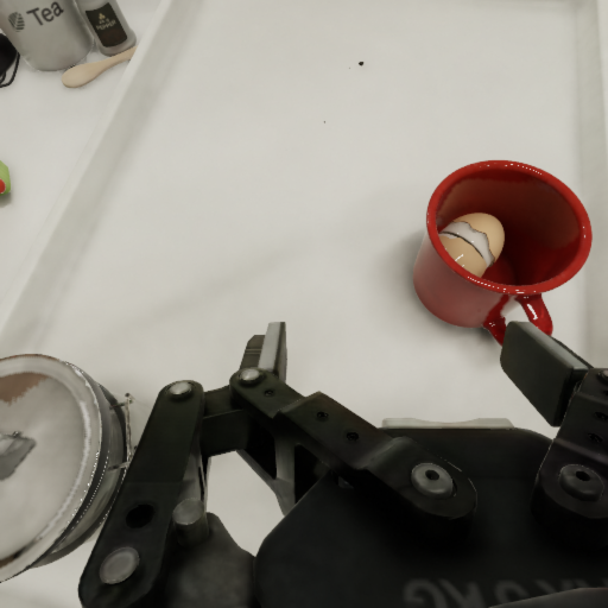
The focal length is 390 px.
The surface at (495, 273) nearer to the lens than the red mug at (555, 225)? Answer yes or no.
no
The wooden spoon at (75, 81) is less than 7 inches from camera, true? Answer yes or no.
no
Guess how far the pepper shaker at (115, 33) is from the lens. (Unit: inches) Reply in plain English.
The pepper shaker at (115, 33) sits about 16.5 inches away.
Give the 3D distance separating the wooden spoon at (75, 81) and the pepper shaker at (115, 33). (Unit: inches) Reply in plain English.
Straight line: 2.6 inches.
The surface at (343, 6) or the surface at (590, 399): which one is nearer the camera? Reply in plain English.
Should be the surface at (590, 399).
